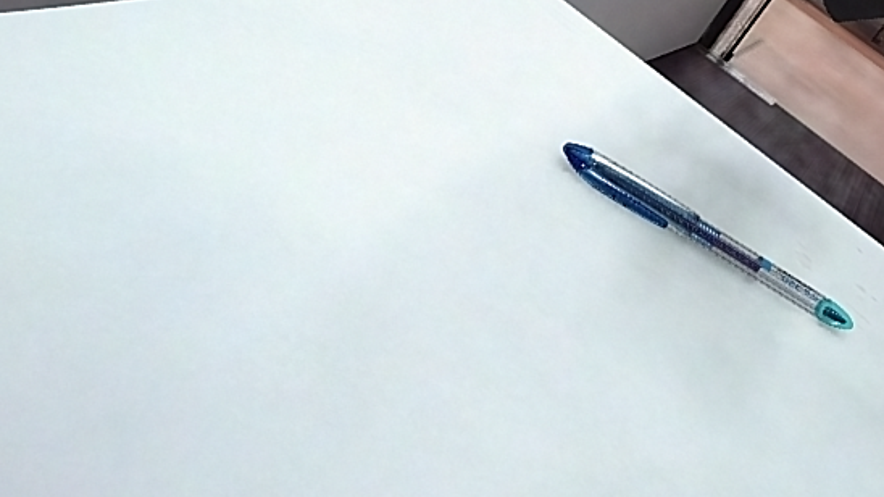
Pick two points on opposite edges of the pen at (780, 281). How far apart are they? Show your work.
Physical size: about 8.3 cm
Edge pixels: (695, 228), (852, 327)
Size in pixels = sqrt((852 - 695)^2 + (327 - 228)^2) = 186 px
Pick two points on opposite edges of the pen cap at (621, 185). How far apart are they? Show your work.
Physical size: about 6.4 cm
Edge pixels: (562, 149), (693, 230)
Size in pixels = sqrt((693 - 562)^2 + (230 - 149)^2) = 154 px
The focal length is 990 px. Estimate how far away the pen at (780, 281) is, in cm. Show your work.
Distance from the camera = focal length * physical size / size in pixels = 990 * 8.3 / 186 = 44.2 cm
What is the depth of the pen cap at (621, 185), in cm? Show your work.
Distance from the camera = focal length * physical size / size in pixels = 990 * 6.4 / 154 = 41.1 cm
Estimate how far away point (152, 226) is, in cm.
24.4
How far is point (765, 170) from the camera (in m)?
0.56
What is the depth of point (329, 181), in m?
0.30
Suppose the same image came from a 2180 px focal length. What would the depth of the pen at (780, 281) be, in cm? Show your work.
Distance from the camera = focal length * physical size / size in pixels = 2180 * 8.3 / 186 = 97.3 cm
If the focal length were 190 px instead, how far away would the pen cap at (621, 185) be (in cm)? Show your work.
Distance from the camera = focal length * physical size / size in pixels = 190 * 6.4 / 154 = 7.9 cm
